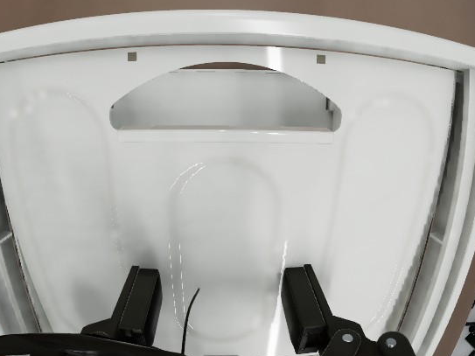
Operator: How should I move, left or right, to get my gripper in line with the spot at (422,7)?
Robot: right
Operator: How far from the camera would you say the spot at (422,7) is? Measure in centimetres.
Robot: 31.1cm
